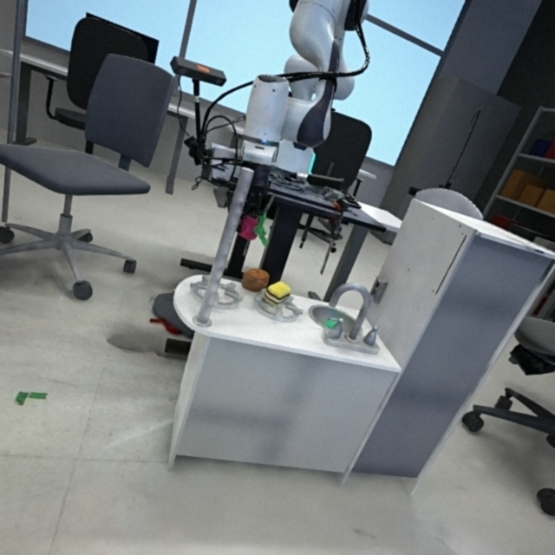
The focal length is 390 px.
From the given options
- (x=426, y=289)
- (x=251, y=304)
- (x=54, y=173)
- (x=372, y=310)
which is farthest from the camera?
(x=54, y=173)

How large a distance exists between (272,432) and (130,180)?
1225 millimetres

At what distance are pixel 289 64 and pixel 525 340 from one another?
130.4 centimetres

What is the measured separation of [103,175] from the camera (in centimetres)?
159.6

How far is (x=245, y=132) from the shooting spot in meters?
0.86

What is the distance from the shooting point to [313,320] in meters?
1.07

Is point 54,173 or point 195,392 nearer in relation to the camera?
point 195,392

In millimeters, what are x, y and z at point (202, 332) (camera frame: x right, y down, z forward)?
(-166, 122, 856)

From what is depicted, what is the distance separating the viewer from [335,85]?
3.008 feet

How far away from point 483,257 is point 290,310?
483 mm

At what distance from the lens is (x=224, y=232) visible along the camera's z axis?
31.11 inches

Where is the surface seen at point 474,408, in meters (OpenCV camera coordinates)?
(0.833, 0.555, 1.630)

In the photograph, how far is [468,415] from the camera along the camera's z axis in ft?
5.38

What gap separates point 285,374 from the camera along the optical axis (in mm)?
942

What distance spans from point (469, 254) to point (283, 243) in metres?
0.62

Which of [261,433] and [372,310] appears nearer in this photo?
[261,433]

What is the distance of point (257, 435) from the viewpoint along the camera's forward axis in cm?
101.2
